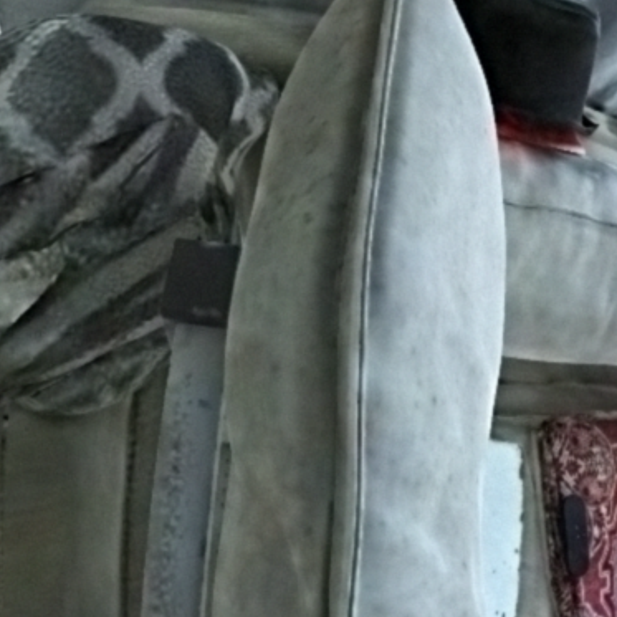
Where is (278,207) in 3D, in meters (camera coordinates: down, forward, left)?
(-0.028, 0.147, 0.008)

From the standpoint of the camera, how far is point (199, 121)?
1.348 feet

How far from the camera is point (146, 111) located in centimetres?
38.6

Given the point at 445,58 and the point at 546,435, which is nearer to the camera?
the point at 445,58

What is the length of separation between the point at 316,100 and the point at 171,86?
0.283m

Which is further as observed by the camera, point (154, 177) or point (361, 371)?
point (154, 177)

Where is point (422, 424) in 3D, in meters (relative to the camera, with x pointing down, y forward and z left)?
(0.030, 0.137, -0.030)

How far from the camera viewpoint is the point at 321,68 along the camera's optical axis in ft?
0.546

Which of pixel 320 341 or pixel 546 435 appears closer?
pixel 320 341

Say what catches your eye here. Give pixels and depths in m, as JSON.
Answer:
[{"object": "gray patterned blanket", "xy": [62, 75], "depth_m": 0.358}, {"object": "beige pillow", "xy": [338, 521], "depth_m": 0.098}, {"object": "beige sofa backrest", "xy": [578, 224], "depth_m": 0.464}, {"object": "black remote", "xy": [579, 541], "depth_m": 0.595}]

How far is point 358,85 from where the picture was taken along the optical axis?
0.154 meters

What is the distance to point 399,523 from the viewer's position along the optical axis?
123mm

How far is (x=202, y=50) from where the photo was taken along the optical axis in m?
0.417

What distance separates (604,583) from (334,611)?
0.713m

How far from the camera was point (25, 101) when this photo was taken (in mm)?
351

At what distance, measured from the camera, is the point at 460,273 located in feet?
0.586

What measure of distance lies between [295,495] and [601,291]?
49.0cm

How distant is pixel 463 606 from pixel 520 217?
388 mm
